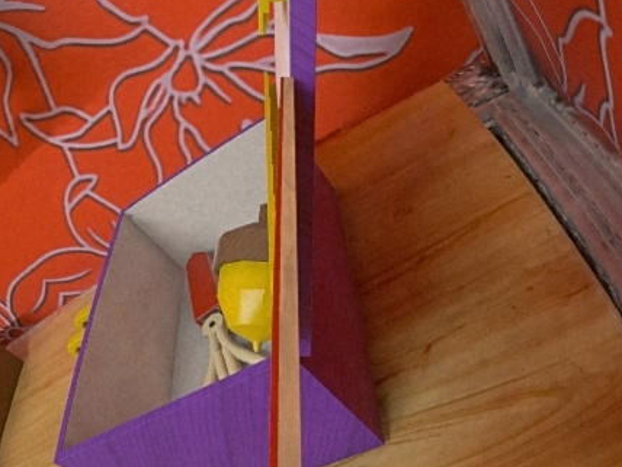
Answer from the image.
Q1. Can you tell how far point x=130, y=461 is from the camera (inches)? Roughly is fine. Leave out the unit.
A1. 10

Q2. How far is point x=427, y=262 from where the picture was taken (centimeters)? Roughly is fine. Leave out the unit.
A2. 34

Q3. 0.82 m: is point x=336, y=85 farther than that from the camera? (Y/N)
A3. N

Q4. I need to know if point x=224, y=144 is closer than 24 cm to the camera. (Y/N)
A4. N

